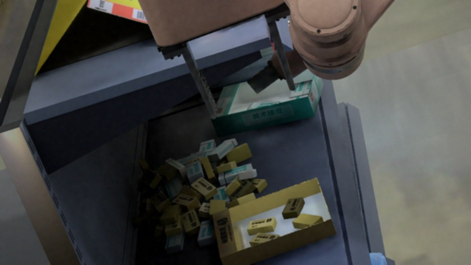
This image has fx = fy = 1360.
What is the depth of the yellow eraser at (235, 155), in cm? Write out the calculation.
True size ≈ 3.7 cm
Edge pixels: (227, 159), (249, 149)
Size in the image = √((249 − 227)² + (159 − 149)²) = 24 px
Distance = focal length × true size ÷ size in the image = 1360 × 3.7 ÷ 24 = 209.7 cm
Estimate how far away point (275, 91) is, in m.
2.236
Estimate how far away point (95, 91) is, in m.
1.556
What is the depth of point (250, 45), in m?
1.536
